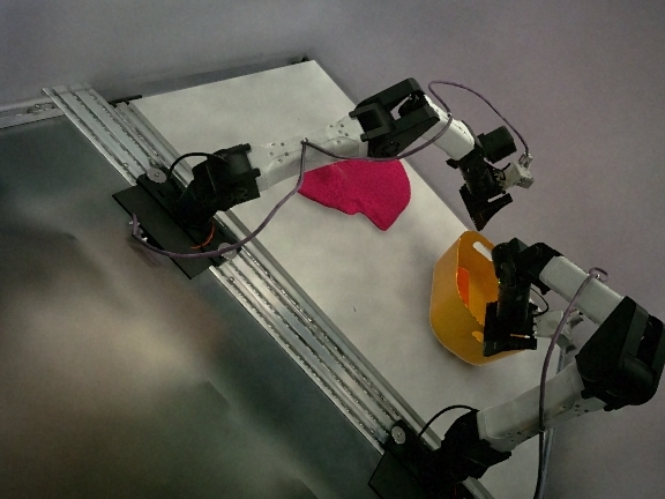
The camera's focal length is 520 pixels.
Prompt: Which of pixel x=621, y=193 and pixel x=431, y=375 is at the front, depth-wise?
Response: pixel x=431, y=375

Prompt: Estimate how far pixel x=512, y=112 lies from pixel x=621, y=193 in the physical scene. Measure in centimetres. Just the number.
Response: 35

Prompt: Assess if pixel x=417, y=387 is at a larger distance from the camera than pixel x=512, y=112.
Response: No

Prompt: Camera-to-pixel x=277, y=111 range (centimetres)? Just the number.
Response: 127

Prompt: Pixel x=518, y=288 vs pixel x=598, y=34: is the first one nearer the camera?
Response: Yes

